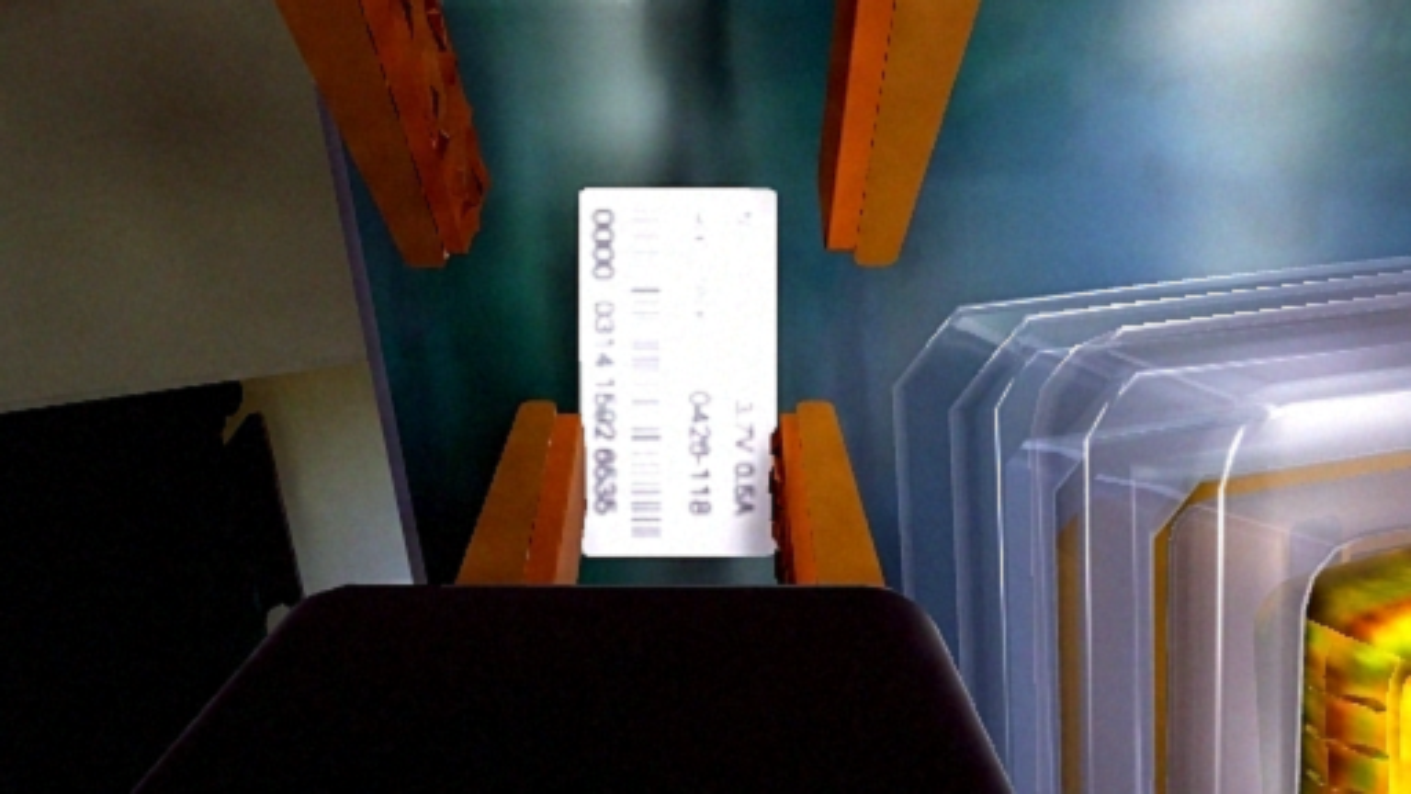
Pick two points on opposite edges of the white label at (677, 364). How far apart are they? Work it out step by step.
Real span ~ 4.5 cm
Endpoints: (677, 187), (677, 556)
Span in the image = 556 - 187 = 369 px
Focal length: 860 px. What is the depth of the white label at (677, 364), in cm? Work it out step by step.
Distance from the camera = focal length * real span / span in the image = 860 * 4.5 / 369 = 10.5 cm
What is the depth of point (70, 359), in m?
0.30
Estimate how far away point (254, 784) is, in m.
0.02
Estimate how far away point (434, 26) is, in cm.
7.7
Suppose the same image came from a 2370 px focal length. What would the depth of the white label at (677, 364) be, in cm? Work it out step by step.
Distance from the camera = focal length * real span / span in the image = 2370 * 4.5 / 369 = 28.9 cm
